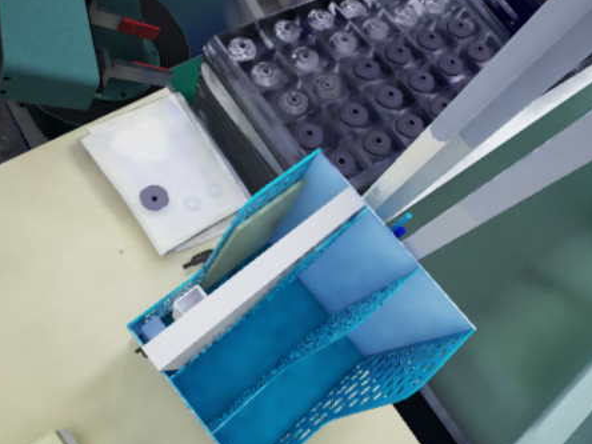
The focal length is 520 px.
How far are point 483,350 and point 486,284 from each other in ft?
0.37

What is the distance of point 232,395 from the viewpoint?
2.386 feet

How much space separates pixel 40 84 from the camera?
41.2 centimetres

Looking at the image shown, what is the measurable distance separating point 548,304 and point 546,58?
0.68 metres

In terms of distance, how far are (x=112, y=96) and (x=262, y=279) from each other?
1065mm

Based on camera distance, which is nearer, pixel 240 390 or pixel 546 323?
pixel 240 390

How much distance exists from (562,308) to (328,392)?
1.514ft

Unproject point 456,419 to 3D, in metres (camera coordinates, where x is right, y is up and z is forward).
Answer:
(0.256, -0.314, 0.829)

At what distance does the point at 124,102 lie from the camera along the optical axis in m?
1.36

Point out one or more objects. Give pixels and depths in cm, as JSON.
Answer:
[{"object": "white sheet", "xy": [164, 128], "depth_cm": 80.8}, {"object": "blue file basket", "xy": [240, 372], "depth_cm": 74.0}, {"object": "olive-green rectangular panel", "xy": [270, 218], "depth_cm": 62.8}]

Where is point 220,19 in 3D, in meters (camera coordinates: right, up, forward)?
(-0.273, 0.736, 1.856)

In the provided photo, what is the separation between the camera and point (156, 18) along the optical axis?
4.831ft

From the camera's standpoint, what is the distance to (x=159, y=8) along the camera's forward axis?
1.49 meters

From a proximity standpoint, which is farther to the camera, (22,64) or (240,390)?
(240,390)

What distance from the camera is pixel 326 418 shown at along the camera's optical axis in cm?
63.4

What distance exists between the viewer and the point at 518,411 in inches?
32.85

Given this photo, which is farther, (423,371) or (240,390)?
(240,390)

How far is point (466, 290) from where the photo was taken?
34.80 inches
